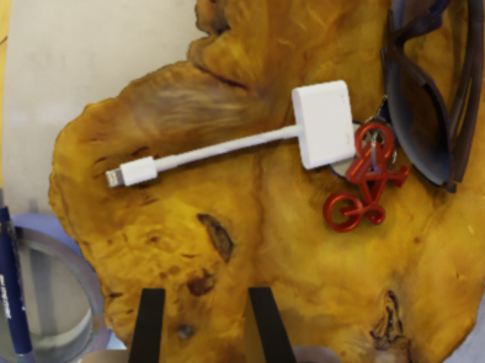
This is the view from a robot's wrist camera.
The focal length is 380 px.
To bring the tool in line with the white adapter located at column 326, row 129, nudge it right.
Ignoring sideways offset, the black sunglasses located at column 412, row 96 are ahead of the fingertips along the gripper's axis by 5 centimeters.
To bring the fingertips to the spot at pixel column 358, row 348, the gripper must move 8 centimeters right, 6 centimeters down and 4 centimeters forward.
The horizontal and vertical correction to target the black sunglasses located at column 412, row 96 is 9 centimeters right and 7 centimeters up.
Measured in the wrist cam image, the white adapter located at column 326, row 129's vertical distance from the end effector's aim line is 5 centimeters up.
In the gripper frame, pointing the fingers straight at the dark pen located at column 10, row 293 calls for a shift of 9 centimeters left and 3 centimeters down.
